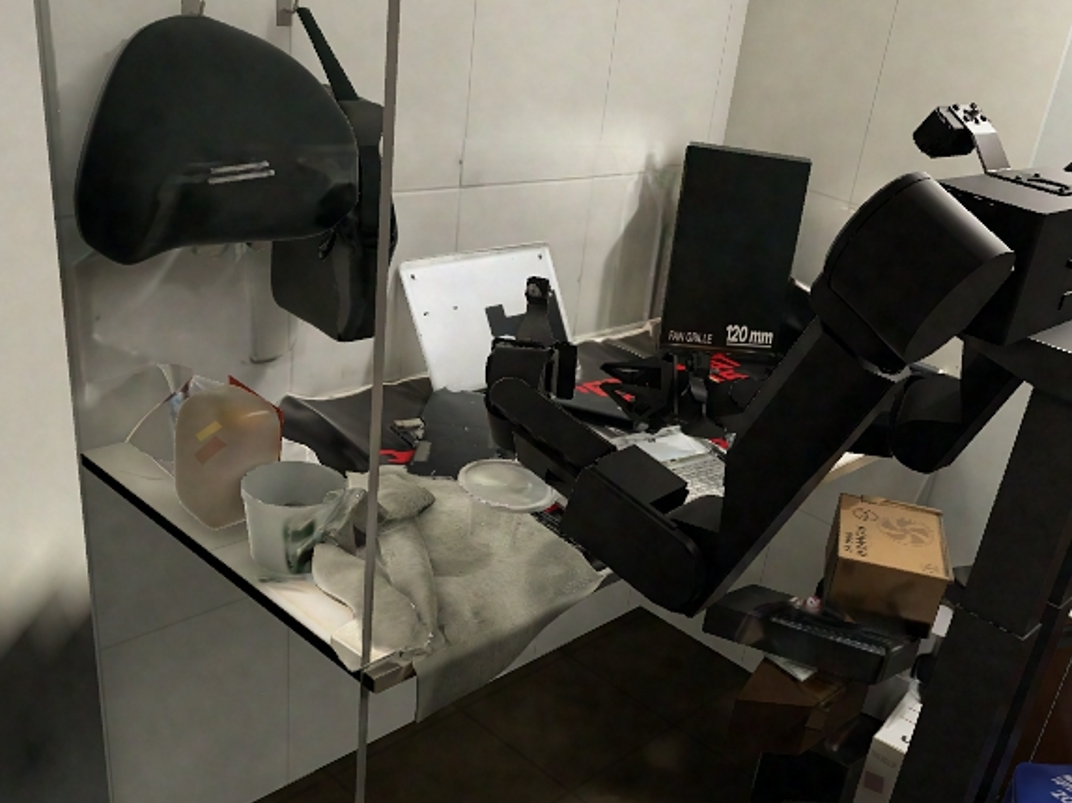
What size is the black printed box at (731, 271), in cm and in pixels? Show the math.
True size ~ 36.3 cm
Opposite edges: (719, 352), (750, 149)
Apparent size = sqrt((750 - 719)**2 + (352 - 149)**2) = 205 px
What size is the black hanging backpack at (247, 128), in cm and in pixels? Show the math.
True size ~ 29.3 cm
Opposite edges: (82, 148), (345, 117)
Apparent size = sqrt((345 - 82)**2 + (148 - 117)**2) = 265 px
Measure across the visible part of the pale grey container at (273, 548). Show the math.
True size ~ 9.2 cm
Opposite edges: (246, 518), (332, 518)
Apparent size = 332 - 246 = 86 px
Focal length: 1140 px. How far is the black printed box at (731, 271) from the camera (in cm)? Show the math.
Depth = focal length * true size / apparent size = 1140 * 36.3 / 205 = 201.9 cm
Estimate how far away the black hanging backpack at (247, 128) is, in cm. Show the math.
Depth = focal length * true size / apparent size = 1140 * 29.3 / 265 = 126.0 cm
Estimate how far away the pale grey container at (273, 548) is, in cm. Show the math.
Depth = focal length * true size / apparent size = 1140 * 9.2 / 86 = 122.0 cm
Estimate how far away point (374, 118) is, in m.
1.38
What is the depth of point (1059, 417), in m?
1.04
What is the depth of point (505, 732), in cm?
222.7
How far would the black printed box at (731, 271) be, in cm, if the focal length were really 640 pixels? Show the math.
Depth = focal length * true size / apparent size = 640 * 36.3 / 205 = 113.3 cm
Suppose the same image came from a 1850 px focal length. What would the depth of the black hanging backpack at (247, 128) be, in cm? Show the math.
Depth = focal length * true size / apparent size = 1850 * 29.3 / 265 = 204.5 cm
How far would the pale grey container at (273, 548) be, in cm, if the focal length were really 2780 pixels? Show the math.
Depth = focal length * true size / apparent size = 2780 * 9.2 / 86 = 297.4 cm
